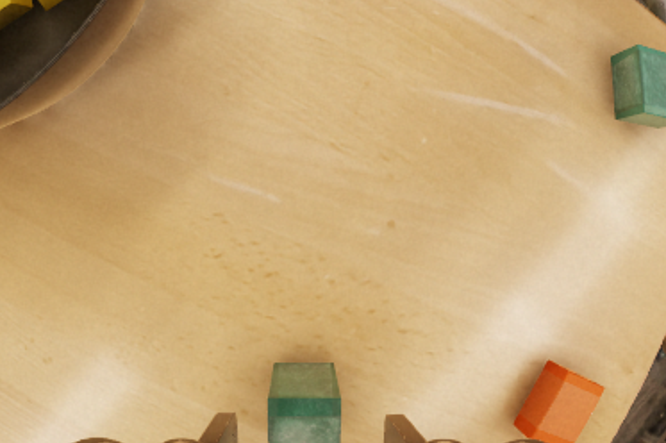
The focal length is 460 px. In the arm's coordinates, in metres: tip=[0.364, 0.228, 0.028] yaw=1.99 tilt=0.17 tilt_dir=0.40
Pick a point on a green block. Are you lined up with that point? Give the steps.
Green block: pixel (311, 411)
Where the gripper would land: (309, 429)
Offset right in the picture ~ 0.001 m
Offset up in the picture ~ 0.007 m
Picture right, in the arm's axes = (cos(yaw), sin(yaw)) = (cos(1.99), sin(1.99)) = (-0.407, 0.913)
Picture up, in the arm's axes = (-sin(yaw), cos(yaw)) = (-0.913, -0.407)
Move = offset right * picture right + offset up * picture up = 0.001 * (-0.407, 0.913) + 0.007 * (-0.913, -0.407) = (-0.007, -0.002) m
New position = tip + move = (0.364, 0.228) + (-0.007, -0.002) = (0.357, 0.226) m
Length of the move = sqrt((-0.007)**2 + (-0.002)**2) = 0.007 m
Lined up (within 0.02 m)? 0.007 < 0.02, so yes
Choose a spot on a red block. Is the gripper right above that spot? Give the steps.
Red block: pixel (557, 402)
Where the gripper would land: (309, 429)
Offset right in the picture ~ 0.114 m
Offset up in the picture ~ -0.006 m (as if seen from straight overhead; perspective puts the point's pixel above the landing spot)
Picture right, in the arm's axes = (cos(yaw), sin(yaw)) = (cos(1.99), sin(1.99)) = (-0.407, 0.913)
Picture up, in the arm's axes = (-sin(yaw), cos(yaw)) = (-0.913, -0.407)
Move = offset right * picture right + offset up * picture up = 0.114 * (-0.407, 0.913) + (-0.006) * (-0.913, -0.407) = (-0.041, 0.107) m
New position = tip + move = (0.364, 0.228) + (-0.041, 0.107) = (0.323, 0.335) m
Length of the move = sqrt((-0.041)**2 + 0.107**2) = 0.115 m
Lined up (within 0.02 m)? 0.115 >= 0.02, so no
